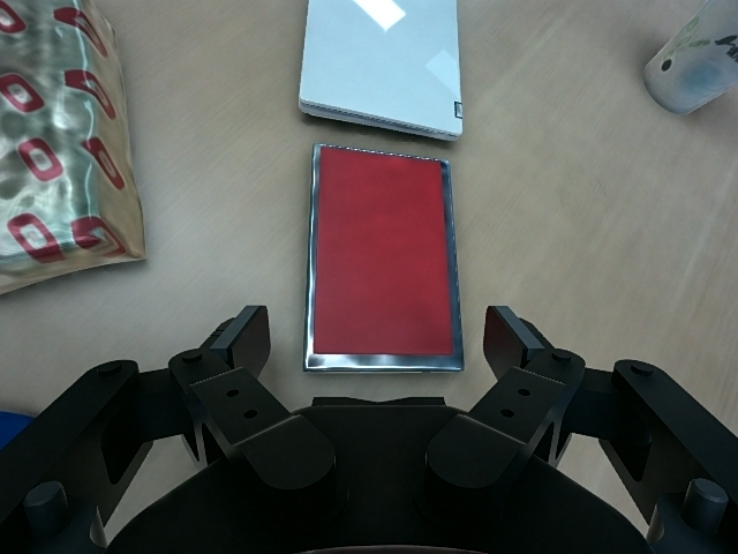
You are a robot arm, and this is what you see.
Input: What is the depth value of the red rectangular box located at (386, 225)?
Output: 205 millimeters
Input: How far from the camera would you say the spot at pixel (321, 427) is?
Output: 79 millimeters
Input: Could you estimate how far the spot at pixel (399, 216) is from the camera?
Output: 208 millimeters
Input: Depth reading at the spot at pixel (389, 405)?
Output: 86 millimeters
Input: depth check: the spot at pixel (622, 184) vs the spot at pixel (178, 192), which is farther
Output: the spot at pixel (622, 184)
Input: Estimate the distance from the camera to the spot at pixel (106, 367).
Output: 98 millimeters
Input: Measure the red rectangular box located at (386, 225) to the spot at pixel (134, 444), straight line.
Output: 145 millimeters
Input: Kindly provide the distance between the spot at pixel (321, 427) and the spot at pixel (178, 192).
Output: 169 millimeters
